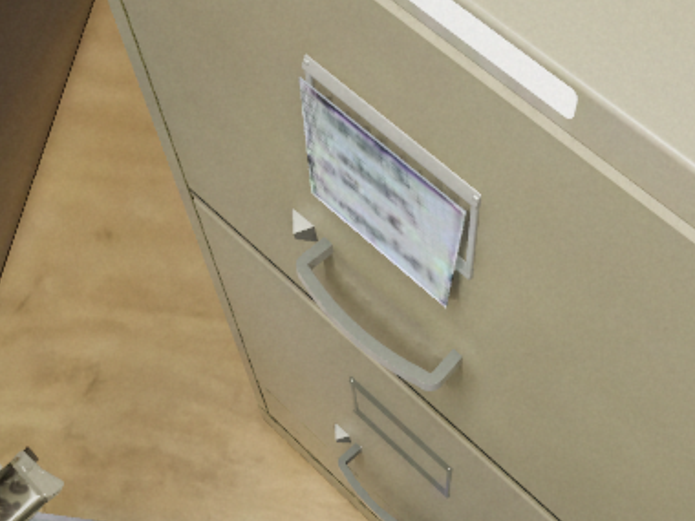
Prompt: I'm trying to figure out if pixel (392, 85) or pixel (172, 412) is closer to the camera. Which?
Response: Pixel (392, 85).

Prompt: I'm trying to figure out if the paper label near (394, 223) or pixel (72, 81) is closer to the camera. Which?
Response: The paper label near (394, 223).

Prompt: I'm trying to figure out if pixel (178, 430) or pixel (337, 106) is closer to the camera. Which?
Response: Pixel (337, 106).

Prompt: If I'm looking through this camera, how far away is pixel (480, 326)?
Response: 17 inches.

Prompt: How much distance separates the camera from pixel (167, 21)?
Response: 19 inches.

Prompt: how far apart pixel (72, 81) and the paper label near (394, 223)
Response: 36 inches.

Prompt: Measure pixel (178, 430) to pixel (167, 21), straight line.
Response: 25 inches.

